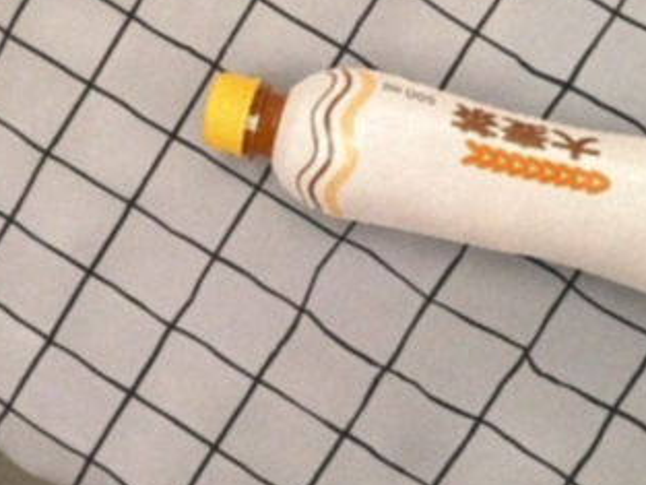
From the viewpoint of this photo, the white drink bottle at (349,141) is 12.6 inches away.
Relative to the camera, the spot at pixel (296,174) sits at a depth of 13.1 inches.
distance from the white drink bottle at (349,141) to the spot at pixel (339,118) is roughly 0.4 inches
